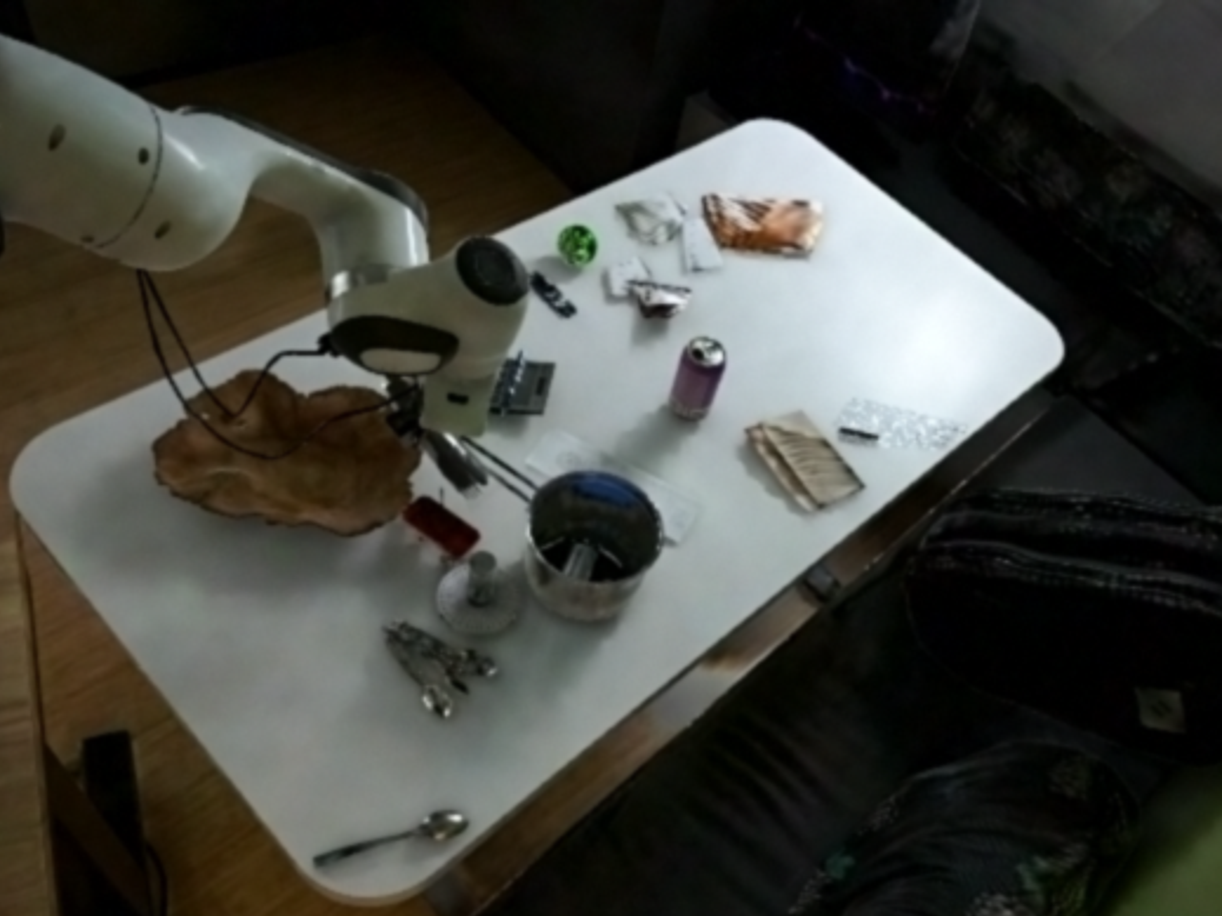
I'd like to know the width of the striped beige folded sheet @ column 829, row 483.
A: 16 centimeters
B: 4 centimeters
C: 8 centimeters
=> A: 16 centimeters
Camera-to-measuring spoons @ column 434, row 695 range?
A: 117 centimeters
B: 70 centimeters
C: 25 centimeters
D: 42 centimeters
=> A: 117 centimeters
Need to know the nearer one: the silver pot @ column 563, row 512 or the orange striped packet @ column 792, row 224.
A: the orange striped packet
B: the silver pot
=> B: the silver pot
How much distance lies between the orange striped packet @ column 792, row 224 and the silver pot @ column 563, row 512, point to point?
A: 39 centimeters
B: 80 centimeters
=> B: 80 centimeters
